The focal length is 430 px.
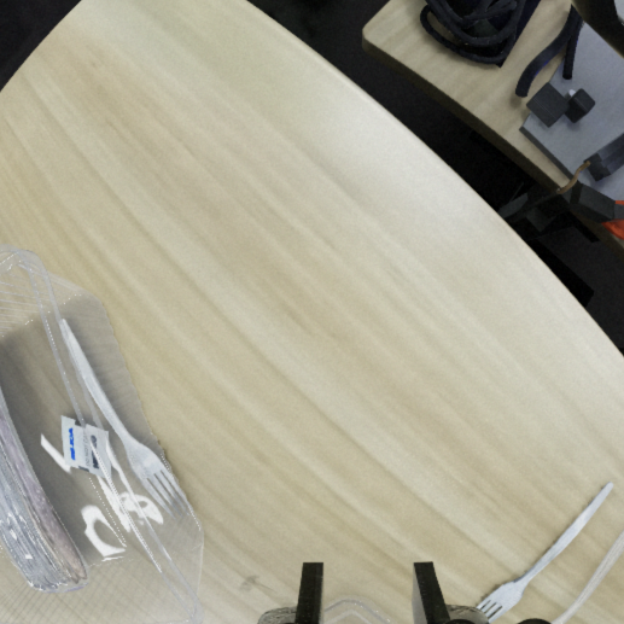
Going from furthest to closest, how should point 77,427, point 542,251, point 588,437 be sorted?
1. point 542,251
2. point 77,427
3. point 588,437

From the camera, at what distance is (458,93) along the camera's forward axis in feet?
1.091

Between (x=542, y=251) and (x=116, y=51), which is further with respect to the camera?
(x=542, y=251)

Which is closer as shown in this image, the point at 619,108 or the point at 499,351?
the point at 499,351

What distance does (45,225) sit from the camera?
0.278 m

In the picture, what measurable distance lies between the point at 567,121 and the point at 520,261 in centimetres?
18.3

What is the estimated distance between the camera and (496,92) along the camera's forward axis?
12.95 inches

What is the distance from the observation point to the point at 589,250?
42.39 inches

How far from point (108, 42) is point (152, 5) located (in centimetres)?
4.6

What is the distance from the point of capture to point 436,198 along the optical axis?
0.251 meters

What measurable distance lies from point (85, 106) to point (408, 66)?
0.276 m

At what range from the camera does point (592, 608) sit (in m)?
0.252

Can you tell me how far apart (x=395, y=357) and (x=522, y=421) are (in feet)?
0.316

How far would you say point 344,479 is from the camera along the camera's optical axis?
0.868ft

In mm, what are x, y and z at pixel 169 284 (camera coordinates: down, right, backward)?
(-17, -92, -270)

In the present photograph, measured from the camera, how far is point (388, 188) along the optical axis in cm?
25.4

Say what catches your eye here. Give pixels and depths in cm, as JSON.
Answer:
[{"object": "fork", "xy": [509, 594], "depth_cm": 25.5}]

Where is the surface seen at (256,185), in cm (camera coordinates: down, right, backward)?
(-7.9, -3.6, -26.1)
